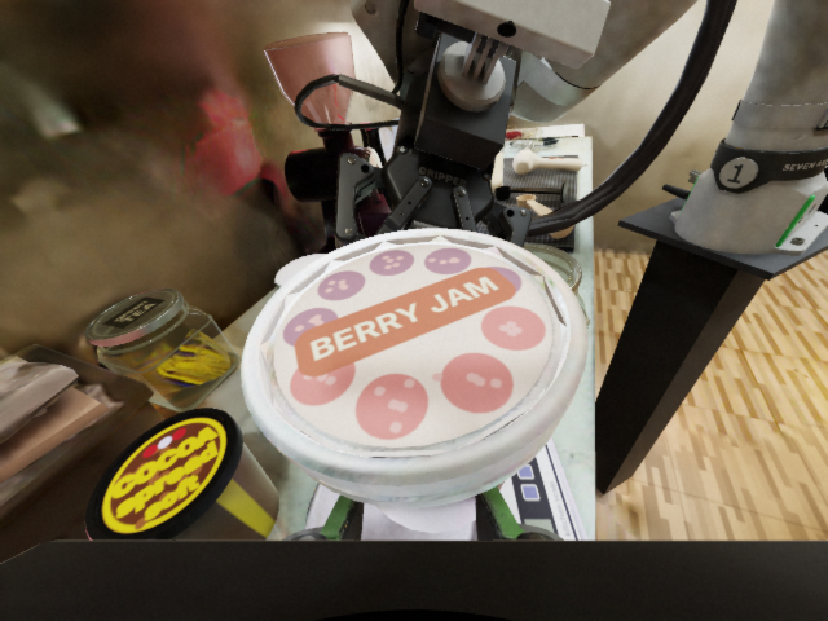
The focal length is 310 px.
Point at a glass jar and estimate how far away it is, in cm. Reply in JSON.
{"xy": [194, 373], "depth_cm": 39.0}
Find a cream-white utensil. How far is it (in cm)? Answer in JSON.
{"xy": [532, 162], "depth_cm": 84.6}
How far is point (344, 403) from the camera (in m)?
0.101
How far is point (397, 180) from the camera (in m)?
0.209
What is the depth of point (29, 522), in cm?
21.5
